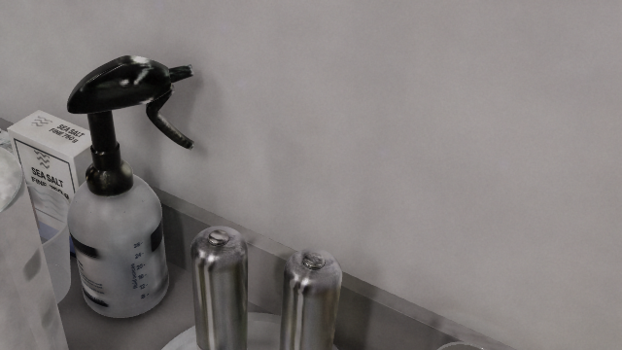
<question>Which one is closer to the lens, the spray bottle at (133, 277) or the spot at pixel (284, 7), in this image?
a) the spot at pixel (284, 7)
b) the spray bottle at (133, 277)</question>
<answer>a</answer>
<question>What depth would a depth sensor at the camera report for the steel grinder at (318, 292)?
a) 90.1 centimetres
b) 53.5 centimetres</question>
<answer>b</answer>
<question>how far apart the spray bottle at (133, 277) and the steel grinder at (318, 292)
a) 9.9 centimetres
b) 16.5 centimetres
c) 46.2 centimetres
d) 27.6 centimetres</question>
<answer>d</answer>
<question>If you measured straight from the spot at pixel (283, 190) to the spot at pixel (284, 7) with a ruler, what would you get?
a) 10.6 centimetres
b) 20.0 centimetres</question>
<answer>b</answer>
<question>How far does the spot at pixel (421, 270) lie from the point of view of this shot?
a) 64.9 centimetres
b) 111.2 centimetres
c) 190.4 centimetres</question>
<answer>a</answer>
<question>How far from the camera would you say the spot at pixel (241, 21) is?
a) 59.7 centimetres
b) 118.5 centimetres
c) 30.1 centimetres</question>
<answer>a</answer>
